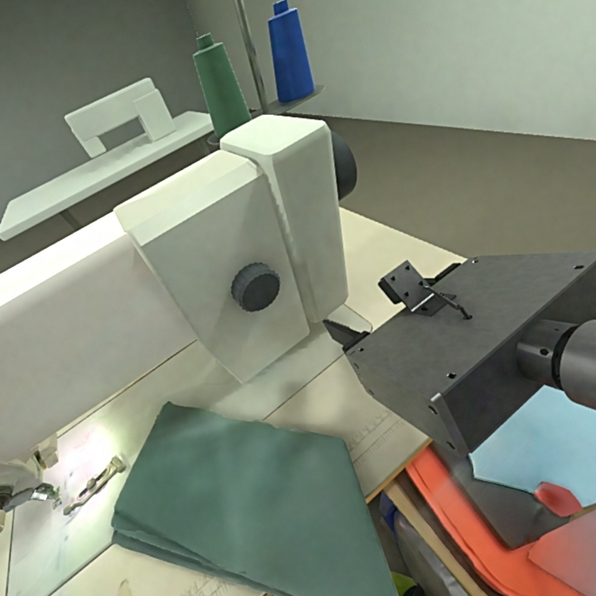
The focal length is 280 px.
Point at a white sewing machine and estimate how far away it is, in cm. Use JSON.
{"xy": [72, 333], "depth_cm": 21.8}
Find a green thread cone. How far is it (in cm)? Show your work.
Location: (213, 70)
Edge pixels: (203, 90), (236, 77)
Apparent span = sqrt((236 - 203)^2 + (90 - 77)^2) = 35 px
Real span ≈ 5.5 cm
Distance from the camera = focal length * real span / apparent span = 280 * 5.5 / 35 = 44.0 cm
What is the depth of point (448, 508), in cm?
39.8
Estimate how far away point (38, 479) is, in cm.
29.2
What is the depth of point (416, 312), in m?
0.21
